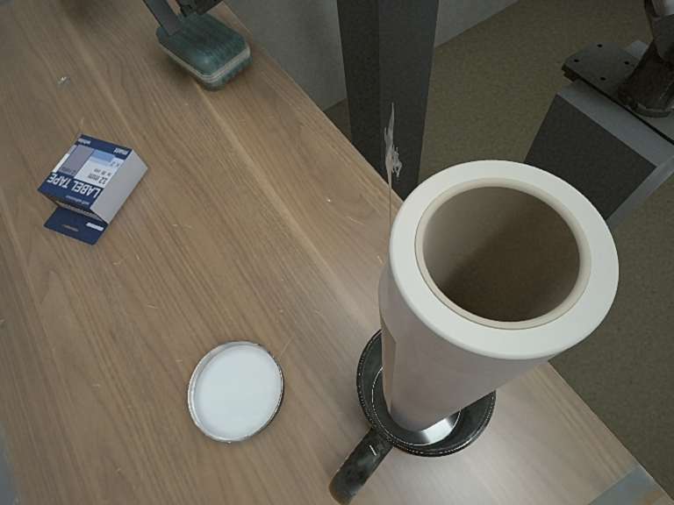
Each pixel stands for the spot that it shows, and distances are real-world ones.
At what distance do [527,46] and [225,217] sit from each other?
1.74 metres

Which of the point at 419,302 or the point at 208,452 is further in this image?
the point at 208,452

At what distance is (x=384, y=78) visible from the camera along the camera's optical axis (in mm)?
865

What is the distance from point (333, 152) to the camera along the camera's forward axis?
19.73 inches

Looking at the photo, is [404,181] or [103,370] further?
[404,181]

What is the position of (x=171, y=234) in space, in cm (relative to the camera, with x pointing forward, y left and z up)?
(47.5, 18.7, 2.0)

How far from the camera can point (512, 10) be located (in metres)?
1.82

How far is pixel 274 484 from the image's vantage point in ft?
1.17

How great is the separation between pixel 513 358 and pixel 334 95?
5.596ft

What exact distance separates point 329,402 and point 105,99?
0.51 metres

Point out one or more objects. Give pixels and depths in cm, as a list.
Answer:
- white jar lid [251, 379]: 39.4 cm
- label tape box [110, 174]: 47.5 cm
- plastic wrap roll [491, 283]: 13.6 cm

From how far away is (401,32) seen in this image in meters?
0.80

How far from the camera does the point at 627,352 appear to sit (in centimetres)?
117.9

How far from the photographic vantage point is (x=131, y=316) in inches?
17.22

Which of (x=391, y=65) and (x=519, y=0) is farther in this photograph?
(x=519, y=0)

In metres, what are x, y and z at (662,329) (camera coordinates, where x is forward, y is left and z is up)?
(1.196, -0.927, -0.219)

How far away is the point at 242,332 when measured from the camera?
417mm

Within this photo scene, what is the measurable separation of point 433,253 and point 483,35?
1.98 metres
